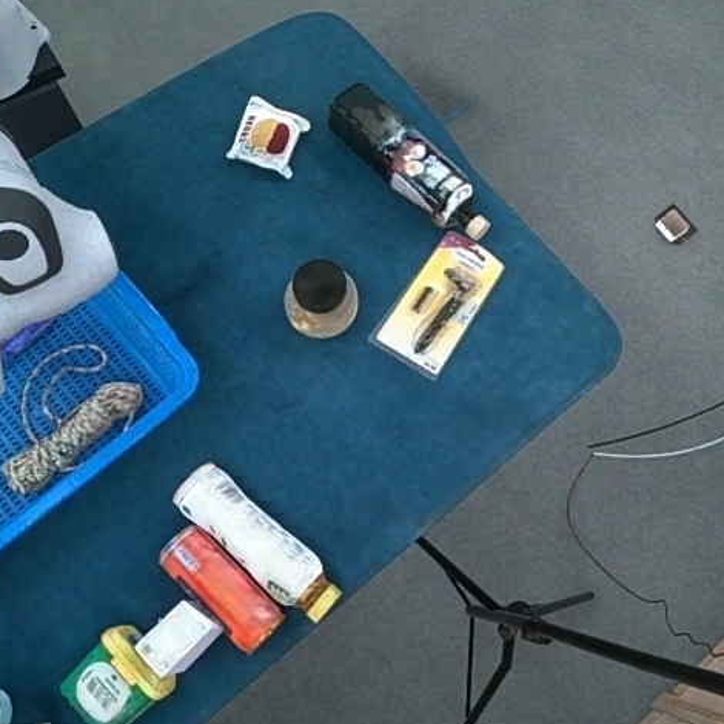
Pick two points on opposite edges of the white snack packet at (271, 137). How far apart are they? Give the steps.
Physical size ≈ 7.7 cm
Edges: (240, 125), (293, 146)
Apparent size = √((293 − 240)² + (146 − 125)²) = 57 px
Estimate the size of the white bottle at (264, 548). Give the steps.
Physical size ≈ 20.0 cm
Edges: (188, 477), (318, 599)
Apparent size = √((318 − 188)² + (599 − 477)²) = 178 px
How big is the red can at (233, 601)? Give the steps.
Physical size ≈ 14.9 cm
Edges: (174, 539), (267, 637)
Apparent size = √((267 − 174)² + (637 − 539)²) = 135 px
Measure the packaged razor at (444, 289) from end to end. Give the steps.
Physical size ≈ 19.9 cm
Edges: (400, 361), (474, 242)
Apparent size = √((474 − 400)² + (361 − 242)²) = 140 px
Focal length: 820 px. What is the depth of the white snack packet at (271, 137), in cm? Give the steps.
Distance = focal length × physical size ÷ apparent size = 820 × 7.7 ÷ 57 = 110.8 cm
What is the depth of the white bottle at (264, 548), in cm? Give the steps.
Distance = focal length × physical size ÷ apparent size = 820 × 20.0 ÷ 178 = 92.1 cm
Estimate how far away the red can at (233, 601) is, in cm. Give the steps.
Distance = focal length × physical size ÷ apparent size = 820 × 14.9 ÷ 135 = 90.5 cm
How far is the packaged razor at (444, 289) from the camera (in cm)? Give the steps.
Distance = focal length × physical size ÷ apparent size = 820 × 19.9 ÷ 140 = 116.6 cm
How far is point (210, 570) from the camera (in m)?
0.901
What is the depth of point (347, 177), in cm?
115.6
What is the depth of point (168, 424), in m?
1.003
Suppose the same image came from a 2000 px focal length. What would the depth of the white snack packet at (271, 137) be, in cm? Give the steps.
Distance = focal length × physical size ÷ apparent size = 2000 × 7.7 ÷ 57 = 270.2 cm
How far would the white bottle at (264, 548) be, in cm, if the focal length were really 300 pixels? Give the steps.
Distance = focal length × physical size ÷ apparent size = 300 × 20.0 ÷ 178 = 33.7 cm
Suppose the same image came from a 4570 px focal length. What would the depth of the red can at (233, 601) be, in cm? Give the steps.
Distance = focal length × physical size ÷ apparent size = 4570 × 14.9 ÷ 135 = 504.4 cm
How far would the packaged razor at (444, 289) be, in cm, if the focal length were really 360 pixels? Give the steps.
Distance = focal length × physical size ÷ apparent size = 360 × 19.9 ÷ 140 = 51.2 cm
